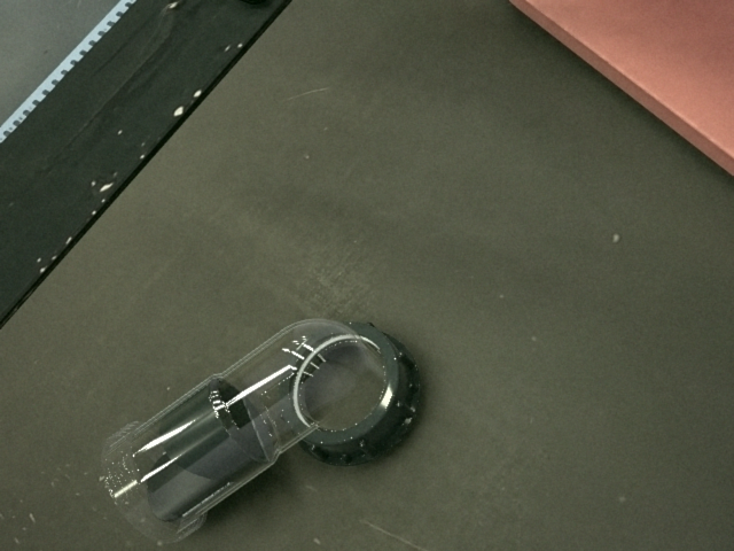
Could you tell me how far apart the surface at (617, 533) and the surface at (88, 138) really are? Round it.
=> Best guess: 16 in.
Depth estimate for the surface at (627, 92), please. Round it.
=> Its depth is about 16 in.
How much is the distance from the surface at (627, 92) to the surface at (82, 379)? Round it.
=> Estimated: 13 in.
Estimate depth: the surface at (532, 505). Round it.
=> It's about 14 in away.
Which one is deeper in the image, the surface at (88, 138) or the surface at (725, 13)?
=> The surface at (88, 138) is the farther one.
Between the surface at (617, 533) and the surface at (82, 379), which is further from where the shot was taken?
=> The more distant is the surface at (82, 379).
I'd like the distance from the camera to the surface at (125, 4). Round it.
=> Roughly 24 in from the viewpoint.
